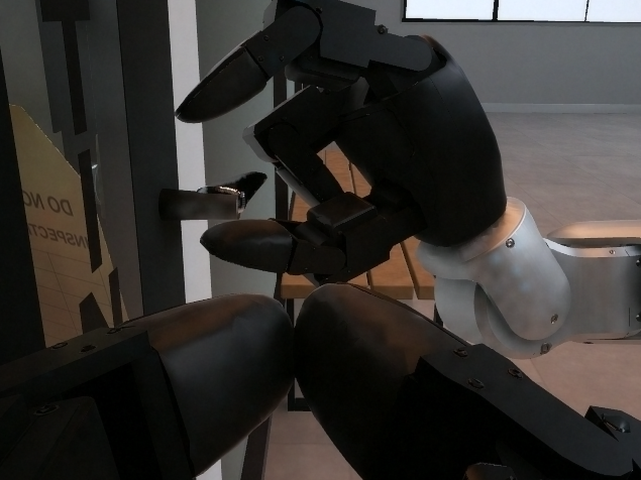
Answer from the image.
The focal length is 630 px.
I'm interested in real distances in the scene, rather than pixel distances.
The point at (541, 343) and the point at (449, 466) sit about 21 centimeters from each other.
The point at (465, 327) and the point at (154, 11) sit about 19 centimeters from each other.
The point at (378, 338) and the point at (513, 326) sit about 20 centimeters from each other.
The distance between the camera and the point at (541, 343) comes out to 28 centimeters.
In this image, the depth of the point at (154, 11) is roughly 17 centimeters.
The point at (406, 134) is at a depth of 24 centimeters.
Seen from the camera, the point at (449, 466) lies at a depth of 9 centimeters.
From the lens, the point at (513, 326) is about 27 centimeters away.
